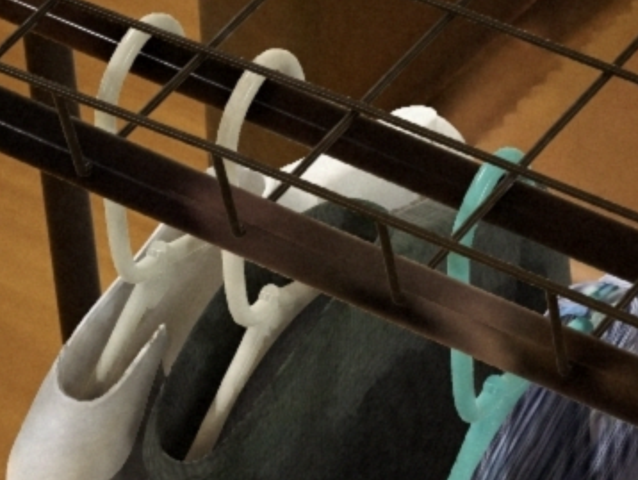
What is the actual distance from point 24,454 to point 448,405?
8.84 inches

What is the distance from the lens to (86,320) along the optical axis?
1.240 m

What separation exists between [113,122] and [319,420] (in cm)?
14.5

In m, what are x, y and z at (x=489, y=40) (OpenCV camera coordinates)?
(0.133, -0.155, 2.819)

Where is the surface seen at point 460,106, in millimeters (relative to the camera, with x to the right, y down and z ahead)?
(107, -101, 2729)

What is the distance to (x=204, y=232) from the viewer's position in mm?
1038

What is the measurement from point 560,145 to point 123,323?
1.459m

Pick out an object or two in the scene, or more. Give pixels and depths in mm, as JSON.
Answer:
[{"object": "clothes rack", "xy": [628, 393], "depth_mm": 977}, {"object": "teal plastic hanger", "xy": [473, 413], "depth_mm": 1174}, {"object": "white hanger", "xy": [266, 329], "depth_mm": 1230}]

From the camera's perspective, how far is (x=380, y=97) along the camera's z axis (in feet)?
8.837

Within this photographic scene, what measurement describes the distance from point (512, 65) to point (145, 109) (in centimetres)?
171.6

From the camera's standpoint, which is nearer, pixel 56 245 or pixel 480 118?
pixel 56 245

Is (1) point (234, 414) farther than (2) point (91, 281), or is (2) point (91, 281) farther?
(2) point (91, 281)

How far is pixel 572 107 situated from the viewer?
1062mm

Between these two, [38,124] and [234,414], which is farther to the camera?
[234,414]

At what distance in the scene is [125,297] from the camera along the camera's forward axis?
1.258 m

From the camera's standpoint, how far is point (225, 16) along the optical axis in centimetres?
259.8

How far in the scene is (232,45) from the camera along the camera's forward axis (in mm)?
2612

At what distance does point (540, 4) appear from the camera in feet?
9.343
